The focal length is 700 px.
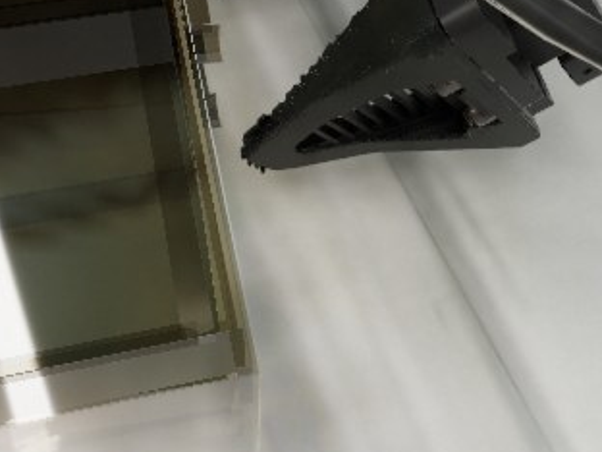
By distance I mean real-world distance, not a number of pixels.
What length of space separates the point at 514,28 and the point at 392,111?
1.66 inches

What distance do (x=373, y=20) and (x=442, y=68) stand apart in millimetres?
19

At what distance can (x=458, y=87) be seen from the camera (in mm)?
163

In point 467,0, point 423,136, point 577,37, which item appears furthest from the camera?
point 423,136

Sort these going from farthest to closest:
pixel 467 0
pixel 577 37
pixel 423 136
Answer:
pixel 423 136 > pixel 467 0 > pixel 577 37

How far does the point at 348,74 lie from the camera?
0.539 feet

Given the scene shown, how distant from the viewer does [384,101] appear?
190 millimetres

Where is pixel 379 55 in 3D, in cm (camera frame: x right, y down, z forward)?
(1.7, -3.8, 15.5)

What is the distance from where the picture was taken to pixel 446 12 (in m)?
0.143

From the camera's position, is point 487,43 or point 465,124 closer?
point 487,43

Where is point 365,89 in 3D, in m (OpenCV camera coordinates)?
(0.015, -0.032, 0.165)

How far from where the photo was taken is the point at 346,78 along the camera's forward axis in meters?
0.165

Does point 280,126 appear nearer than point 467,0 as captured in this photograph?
No

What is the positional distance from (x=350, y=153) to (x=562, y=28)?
0.108 meters

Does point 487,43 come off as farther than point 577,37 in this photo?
Yes

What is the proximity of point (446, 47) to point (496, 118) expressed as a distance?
4.2 cm

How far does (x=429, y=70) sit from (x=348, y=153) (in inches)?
2.27

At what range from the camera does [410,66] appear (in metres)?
0.152

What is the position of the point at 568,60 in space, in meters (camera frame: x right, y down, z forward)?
(0.066, -0.041, 0.175)

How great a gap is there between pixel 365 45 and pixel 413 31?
16mm

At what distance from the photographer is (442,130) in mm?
195

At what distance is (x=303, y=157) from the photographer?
8.19 inches

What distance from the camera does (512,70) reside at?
0.523 ft
